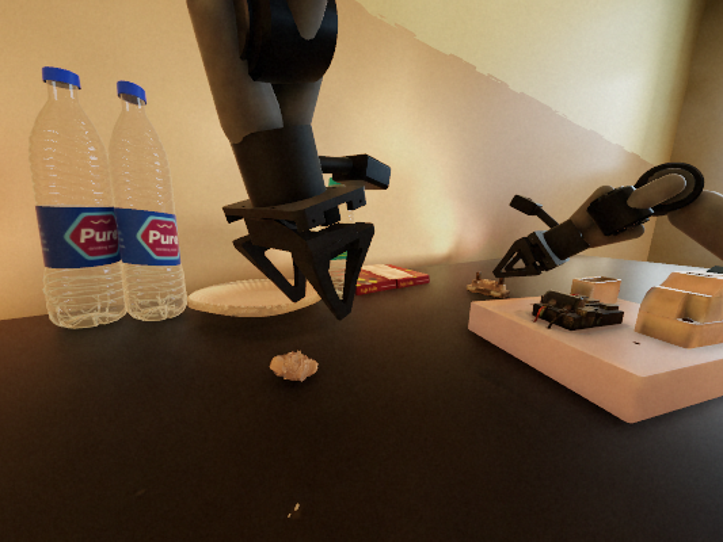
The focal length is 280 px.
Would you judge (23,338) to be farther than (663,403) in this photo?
Yes

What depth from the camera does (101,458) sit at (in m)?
0.171

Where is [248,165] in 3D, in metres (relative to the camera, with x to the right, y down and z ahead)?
(-0.073, -0.067, 0.182)

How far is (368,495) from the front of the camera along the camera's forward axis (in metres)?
0.152

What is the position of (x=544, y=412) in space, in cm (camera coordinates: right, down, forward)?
(14.6, 11.4, 22.2)

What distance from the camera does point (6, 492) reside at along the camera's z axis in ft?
0.491

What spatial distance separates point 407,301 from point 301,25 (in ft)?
1.389

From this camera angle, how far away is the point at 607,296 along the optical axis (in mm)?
380

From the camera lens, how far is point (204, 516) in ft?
0.458

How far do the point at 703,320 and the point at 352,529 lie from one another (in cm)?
34.6

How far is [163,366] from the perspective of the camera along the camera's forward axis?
27.3 centimetres

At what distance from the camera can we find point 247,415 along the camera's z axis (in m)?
0.210

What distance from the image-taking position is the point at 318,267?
18.1 centimetres

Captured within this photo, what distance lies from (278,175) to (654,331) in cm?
37.6

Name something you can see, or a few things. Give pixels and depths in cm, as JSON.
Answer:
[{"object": "fuse carrier", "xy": [486, 283], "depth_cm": 57.1}, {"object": "crumpled tissue", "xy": [299, 366], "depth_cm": 24.8}, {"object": "switchboard", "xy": [662, 334], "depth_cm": 26.8}, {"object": "clear bottle", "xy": [86, 258], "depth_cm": 33.9}]

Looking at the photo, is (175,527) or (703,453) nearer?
(175,527)

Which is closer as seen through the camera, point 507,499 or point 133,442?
point 507,499

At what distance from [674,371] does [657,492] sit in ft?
0.352
